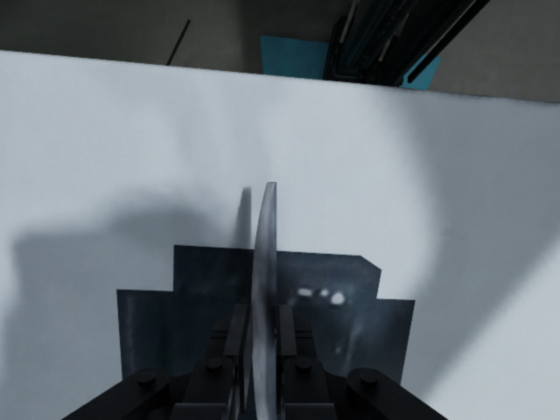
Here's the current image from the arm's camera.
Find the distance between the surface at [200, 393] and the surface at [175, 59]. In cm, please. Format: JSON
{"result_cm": 87.3}

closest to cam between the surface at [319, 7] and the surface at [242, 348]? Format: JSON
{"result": "surface at [242, 348]"}

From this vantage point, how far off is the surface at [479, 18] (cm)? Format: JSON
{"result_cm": 83.5}

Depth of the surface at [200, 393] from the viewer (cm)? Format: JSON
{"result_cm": 10.2}

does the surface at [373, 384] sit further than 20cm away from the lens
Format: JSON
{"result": false}

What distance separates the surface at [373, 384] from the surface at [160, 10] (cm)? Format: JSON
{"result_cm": 91.4}

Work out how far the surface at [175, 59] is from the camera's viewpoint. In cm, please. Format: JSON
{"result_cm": 85.5}

